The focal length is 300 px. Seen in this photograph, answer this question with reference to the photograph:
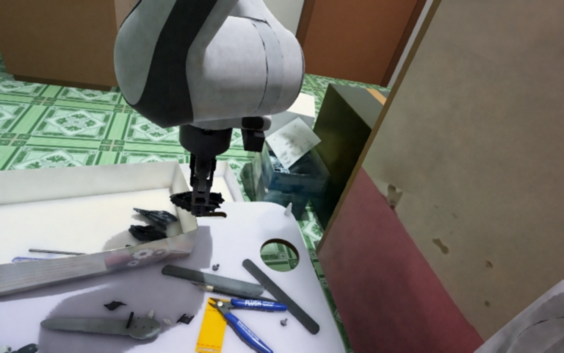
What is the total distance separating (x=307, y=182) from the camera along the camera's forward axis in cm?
96.5

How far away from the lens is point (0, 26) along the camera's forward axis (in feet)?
3.919

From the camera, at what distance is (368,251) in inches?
27.67

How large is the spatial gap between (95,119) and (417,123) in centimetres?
126.1

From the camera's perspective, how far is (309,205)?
1.150 m

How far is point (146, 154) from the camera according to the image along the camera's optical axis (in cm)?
115.5

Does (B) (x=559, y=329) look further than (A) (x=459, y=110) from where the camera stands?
No

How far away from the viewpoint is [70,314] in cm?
42.5

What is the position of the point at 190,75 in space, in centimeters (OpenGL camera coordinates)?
(-7.0, 7.7, -22.6)

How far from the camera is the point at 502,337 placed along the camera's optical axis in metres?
0.216

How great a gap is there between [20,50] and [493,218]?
1.743 m

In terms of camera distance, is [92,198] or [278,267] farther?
[278,267]

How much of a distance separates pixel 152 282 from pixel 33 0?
1337 millimetres

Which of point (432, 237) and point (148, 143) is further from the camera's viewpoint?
point (148, 143)

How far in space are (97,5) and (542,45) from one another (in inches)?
58.34

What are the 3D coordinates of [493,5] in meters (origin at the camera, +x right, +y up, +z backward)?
(0.312, 0.252, -0.438)

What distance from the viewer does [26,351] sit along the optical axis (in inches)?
13.70
